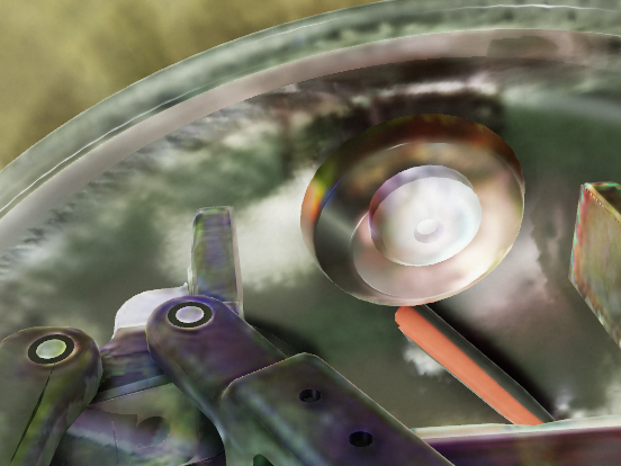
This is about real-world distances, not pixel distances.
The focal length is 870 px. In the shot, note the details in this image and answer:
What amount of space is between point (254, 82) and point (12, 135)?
2.60 inches

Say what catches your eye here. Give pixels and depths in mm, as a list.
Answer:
- round stepped knob (392, 208): 166 mm

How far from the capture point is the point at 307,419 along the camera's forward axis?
3.56 inches

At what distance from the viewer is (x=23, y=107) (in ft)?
0.62

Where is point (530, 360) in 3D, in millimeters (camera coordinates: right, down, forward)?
(57, 33, 229)

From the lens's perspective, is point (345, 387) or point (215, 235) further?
point (215, 235)

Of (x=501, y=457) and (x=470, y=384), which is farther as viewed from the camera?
(x=470, y=384)

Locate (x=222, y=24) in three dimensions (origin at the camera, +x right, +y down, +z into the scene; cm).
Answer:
(-1.9, -4.6, 19.0)

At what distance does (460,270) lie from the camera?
0.606 ft

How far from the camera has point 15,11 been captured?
18.2 centimetres

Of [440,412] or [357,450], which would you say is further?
[440,412]

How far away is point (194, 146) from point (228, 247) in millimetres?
39

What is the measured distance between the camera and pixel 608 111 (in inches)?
7.28

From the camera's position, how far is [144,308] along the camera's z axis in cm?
13.1

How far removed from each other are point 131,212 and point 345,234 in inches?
1.81

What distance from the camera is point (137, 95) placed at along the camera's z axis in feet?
0.48

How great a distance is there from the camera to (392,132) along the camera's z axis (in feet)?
0.56

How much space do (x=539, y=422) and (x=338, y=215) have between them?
0.303ft
